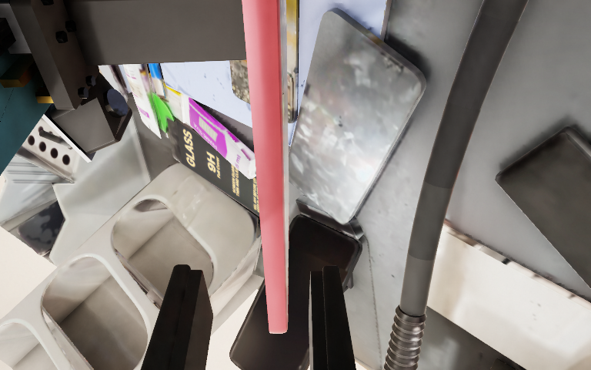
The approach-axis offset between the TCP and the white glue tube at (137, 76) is 0.34m.
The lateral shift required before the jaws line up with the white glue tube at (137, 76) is 0.15m to the left.
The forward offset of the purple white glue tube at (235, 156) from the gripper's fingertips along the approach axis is 0.25m.
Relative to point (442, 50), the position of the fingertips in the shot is lower.
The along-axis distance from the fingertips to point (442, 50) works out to 0.16m.
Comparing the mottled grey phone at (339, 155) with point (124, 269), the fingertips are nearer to the mottled grey phone at (339, 155).
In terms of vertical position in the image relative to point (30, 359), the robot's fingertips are further up.
